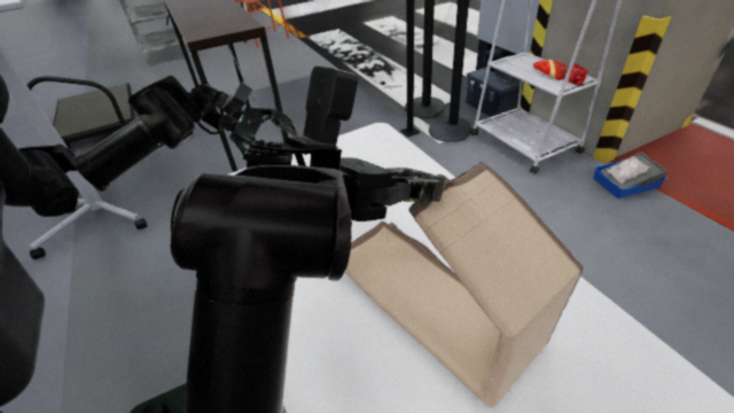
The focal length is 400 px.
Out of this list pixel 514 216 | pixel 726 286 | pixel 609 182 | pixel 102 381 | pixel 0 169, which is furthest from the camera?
pixel 609 182

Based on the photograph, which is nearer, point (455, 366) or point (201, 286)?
point (201, 286)

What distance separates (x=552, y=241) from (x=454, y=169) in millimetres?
1897

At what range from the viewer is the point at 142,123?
2.670 feet

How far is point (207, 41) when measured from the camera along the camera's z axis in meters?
1.718

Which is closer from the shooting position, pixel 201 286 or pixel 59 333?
pixel 201 286

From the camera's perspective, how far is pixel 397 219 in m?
0.943

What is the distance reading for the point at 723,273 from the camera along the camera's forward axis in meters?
1.708

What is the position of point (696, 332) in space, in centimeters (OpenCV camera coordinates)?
(125.9, 47.9, 151.5)

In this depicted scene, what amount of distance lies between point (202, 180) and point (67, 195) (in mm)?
618

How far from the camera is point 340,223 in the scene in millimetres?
288

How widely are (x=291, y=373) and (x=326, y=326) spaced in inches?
4.03

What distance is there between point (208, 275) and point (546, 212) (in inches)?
81.47

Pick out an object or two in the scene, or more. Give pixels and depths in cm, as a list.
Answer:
- rack (544, 140): 218.7 cm
- container (625, 179): 209.7 cm
- snack bag (557, 71): 214.7 cm

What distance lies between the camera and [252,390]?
284 millimetres

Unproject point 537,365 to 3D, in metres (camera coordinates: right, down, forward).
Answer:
(0.282, 0.263, 0.658)

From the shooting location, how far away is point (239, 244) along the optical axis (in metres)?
0.276

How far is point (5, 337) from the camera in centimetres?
42.6
